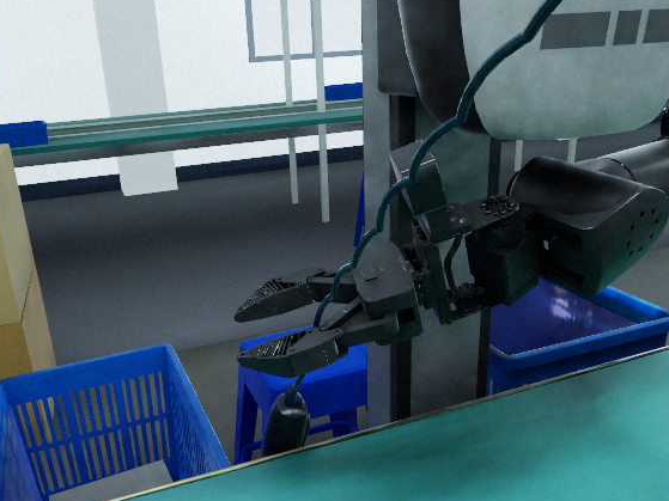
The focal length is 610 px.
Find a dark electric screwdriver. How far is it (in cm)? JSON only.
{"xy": [280, 431], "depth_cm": 62.2}
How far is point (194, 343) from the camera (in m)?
2.441
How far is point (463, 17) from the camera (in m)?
0.462
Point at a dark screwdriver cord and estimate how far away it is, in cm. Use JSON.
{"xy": [534, 24], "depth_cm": 24.9}
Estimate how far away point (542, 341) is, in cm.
156.4
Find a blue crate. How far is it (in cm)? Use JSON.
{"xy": [12, 499], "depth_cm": 118.8}
